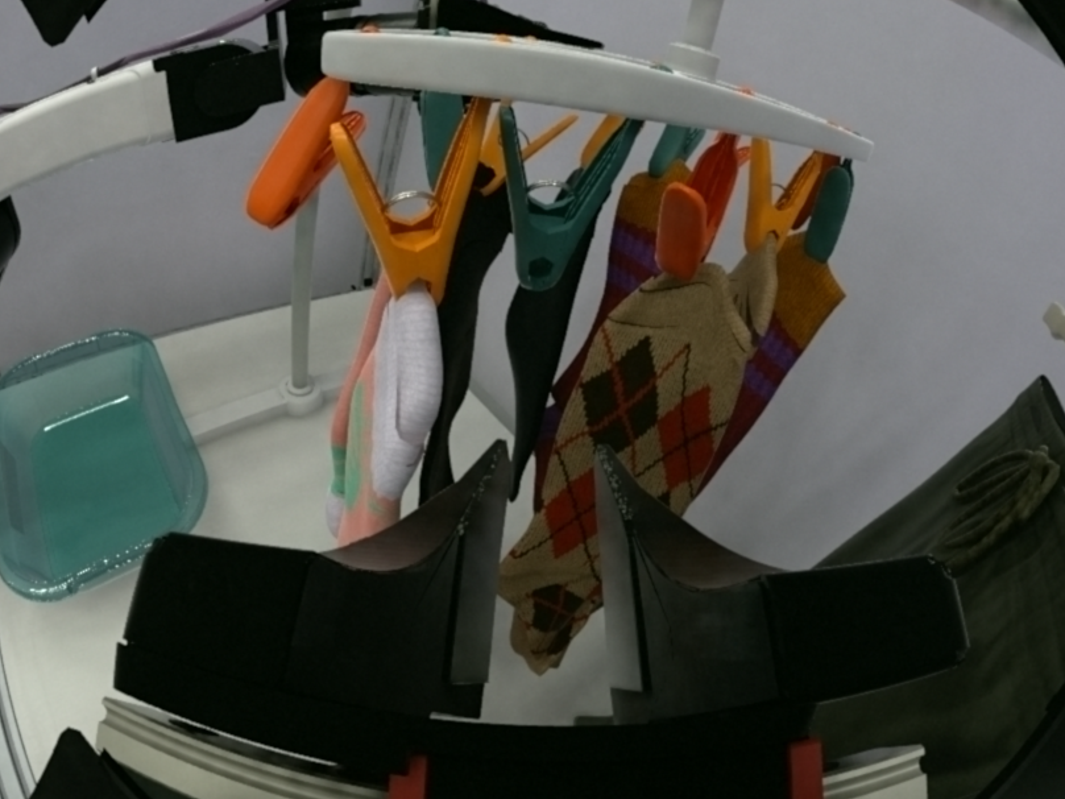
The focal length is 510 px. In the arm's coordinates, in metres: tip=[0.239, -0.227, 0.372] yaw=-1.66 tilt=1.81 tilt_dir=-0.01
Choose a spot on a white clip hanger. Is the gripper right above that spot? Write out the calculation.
White clip hanger: at (612, 82)
Going straight down, the gripper lands at: (416, 730)
Offset right in the picture ≈ -0.016 m, after correcting for the viewing angle (in raw pixels, the point is right of the landing spot)
Offset up in the picture ≈ 0.006 m
Picture right, in the arm's axes = (cos(yaw), sin(yaw)) = (cos(-1.66), sin(-1.66)) = (-0.089, -0.996)
Picture up, in the arm's axes = (-sin(yaw), cos(yaw)) = (0.996, -0.089)
Move = offset right × picture right + offset up × picture up = -0.016 × (-0.089, -0.996) + 0.006 × (0.996, -0.089) = (0.007, 0.015) m
New position = tip + move = (0.239, -0.227) + (0.007, 0.015) = (0.246, -0.212) m
Distance to move = √(0.007² + 0.015²) = 0.017 m
Lined up (within 0.02 m)? 0.017 < 0.02, so yes
